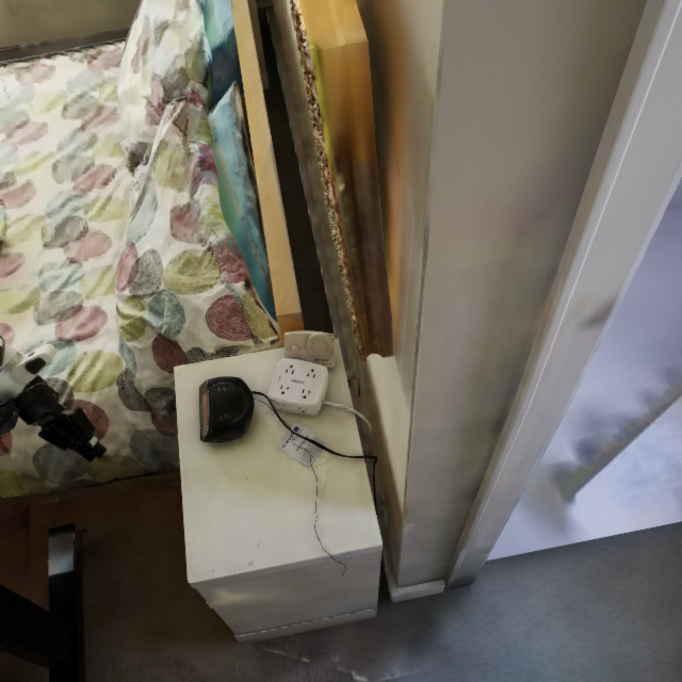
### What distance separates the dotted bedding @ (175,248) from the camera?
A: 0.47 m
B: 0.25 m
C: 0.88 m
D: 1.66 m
D

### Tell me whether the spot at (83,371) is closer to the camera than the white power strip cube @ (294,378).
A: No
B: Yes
A

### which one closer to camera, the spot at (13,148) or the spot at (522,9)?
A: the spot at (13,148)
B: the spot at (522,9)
B

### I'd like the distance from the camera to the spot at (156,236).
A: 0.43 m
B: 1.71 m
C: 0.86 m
B

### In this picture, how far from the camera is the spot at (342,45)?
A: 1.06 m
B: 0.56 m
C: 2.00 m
B

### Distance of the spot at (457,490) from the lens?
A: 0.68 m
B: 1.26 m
B

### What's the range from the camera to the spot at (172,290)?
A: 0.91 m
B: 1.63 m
B

